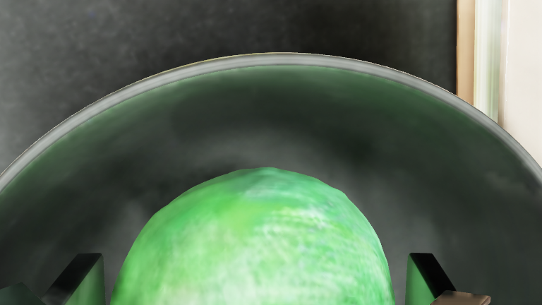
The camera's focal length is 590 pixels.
wrist-cam end effector alignment to point (204, 164): left by 1.6 cm, up by 2.8 cm
L/R of point (220, 170) w.r.t. gripper: left
TCP lateral offset to point (196, 176): left by 1.9 cm
TCP to point (196, 176) along tool axis: 1.6 cm
fingers to point (204, 164) forward along the gripper's pointing direction: 1.5 cm
